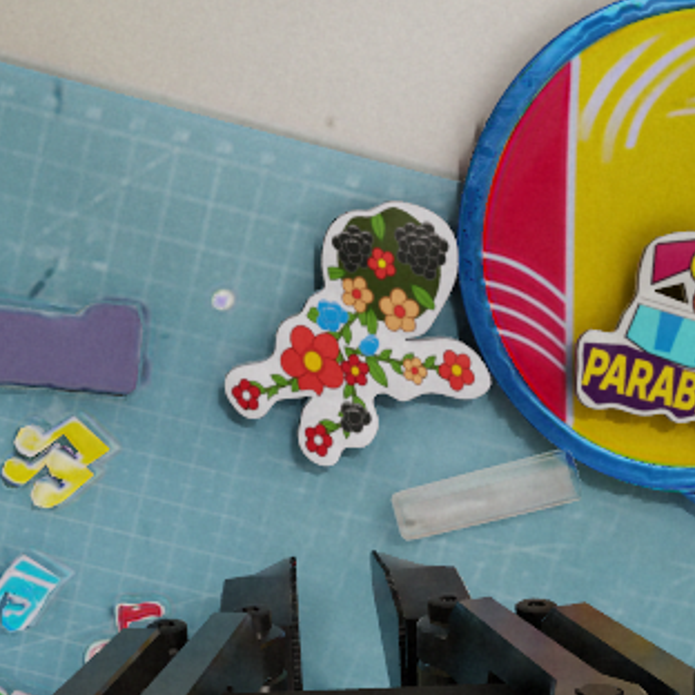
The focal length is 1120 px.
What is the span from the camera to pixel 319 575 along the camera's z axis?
268 mm

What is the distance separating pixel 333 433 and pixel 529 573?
60 millimetres

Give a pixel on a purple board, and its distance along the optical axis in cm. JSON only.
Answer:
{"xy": [112, 333], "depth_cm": 25.6}

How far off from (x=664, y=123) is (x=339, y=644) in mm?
142

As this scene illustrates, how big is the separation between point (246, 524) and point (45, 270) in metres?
0.08

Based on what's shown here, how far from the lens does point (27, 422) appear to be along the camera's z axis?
0.854 ft

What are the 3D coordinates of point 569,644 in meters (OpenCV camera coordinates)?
(0.030, 0.040, 0.151)

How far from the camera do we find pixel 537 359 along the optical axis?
26.0 centimetres

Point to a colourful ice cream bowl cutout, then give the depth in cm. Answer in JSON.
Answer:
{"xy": [644, 375], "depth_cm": 25.5}

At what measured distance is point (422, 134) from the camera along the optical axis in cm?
26.1

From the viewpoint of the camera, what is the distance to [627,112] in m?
0.26

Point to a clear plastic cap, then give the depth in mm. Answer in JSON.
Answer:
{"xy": [511, 480], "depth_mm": 257}

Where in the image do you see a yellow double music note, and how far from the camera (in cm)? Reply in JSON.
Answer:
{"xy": [72, 426], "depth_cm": 25.8}

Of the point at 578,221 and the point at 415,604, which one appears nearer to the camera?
the point at 415,604

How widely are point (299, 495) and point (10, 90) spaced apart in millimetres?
113

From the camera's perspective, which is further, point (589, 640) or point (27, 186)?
point (27, 186)

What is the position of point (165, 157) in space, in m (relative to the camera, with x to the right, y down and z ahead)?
(-0.041, -0.043, 0.256)

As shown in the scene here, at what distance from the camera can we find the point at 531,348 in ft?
0.85

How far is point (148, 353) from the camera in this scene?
0.26 meters

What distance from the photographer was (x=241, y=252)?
259 millimetres

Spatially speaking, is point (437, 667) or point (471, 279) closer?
point (437, 667)
